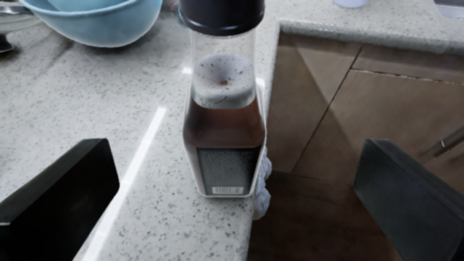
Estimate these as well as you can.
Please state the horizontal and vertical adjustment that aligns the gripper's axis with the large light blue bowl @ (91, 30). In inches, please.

7.9 to the left, 1.5 up

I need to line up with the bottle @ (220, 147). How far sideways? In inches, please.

0.4 to the left

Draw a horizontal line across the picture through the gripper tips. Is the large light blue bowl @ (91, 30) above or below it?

above

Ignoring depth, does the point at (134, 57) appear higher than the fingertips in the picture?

yes

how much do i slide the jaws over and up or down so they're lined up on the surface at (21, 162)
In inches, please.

10.3 to the left, 4.3 down

